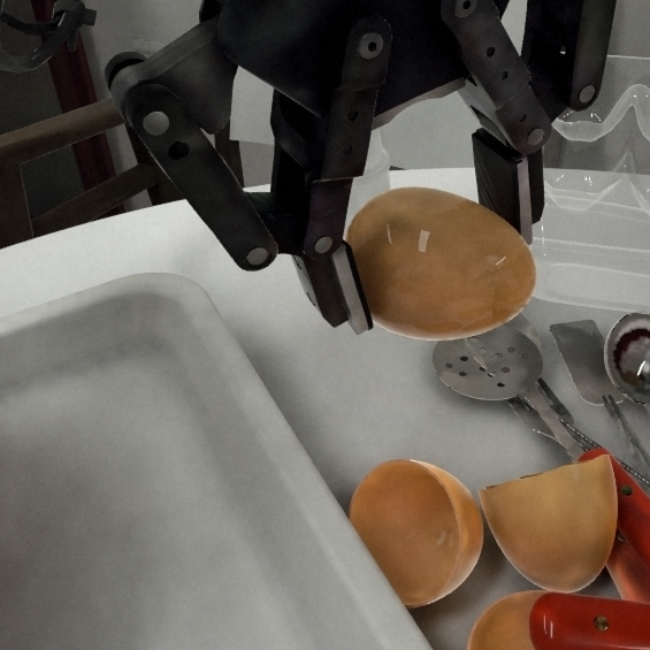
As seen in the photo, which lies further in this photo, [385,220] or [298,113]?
[385,220]

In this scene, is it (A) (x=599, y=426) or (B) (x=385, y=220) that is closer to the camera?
(B) (x=385, y=220)

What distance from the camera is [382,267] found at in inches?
9.65

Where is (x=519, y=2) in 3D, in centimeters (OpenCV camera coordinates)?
(20.5, -33.9, 84.5)

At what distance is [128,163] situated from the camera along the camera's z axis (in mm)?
1470

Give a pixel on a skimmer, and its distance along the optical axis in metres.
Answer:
(521, 377), 0.343 metres

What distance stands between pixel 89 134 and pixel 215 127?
745 millimetres

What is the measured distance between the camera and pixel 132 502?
0.31 m

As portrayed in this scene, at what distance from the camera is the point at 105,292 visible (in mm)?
365

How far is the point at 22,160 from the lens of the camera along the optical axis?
811 millimetres

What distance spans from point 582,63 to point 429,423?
163 millimetres

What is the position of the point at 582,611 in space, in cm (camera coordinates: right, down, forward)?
(6.7, 7.4, 21.6)

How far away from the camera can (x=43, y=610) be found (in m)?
0.28

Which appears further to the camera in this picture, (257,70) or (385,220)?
(385,220)

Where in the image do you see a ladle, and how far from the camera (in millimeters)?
(637, 372), 345 millimeters

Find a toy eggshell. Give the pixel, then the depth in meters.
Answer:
(460,285), 0.238 meters

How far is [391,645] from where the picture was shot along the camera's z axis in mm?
234

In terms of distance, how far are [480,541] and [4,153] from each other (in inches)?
26.47

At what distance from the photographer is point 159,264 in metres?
0.43

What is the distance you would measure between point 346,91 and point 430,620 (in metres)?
0.17
